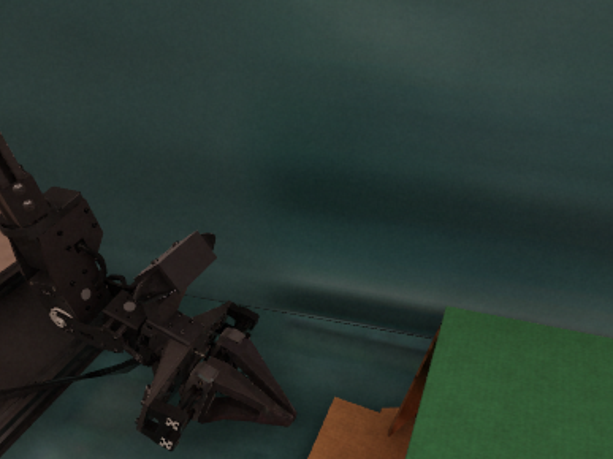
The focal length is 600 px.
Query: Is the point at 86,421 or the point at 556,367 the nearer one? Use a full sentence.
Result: Out of the point at 86,421 and the point at 556,367, closest to the camera is the point at 556,367.
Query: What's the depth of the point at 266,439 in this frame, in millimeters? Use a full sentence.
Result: Relative to the camera, the point at 266,439 sits at a depth of 547 mm.
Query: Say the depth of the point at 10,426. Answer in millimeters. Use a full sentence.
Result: The estimated depth of the point at 10,426 from the camera is 548 mm.
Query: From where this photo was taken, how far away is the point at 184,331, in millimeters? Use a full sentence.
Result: The z-distance from the camera to the point at 184,331 is 514 mm.
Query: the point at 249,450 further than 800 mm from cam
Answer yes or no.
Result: no
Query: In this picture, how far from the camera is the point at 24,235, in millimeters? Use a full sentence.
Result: From the lens, the point at 24,235 is about 479 mm away.
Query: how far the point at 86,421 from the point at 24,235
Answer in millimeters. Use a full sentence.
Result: From the point at 86,421 to the point at 24,235 it is 202 mm.
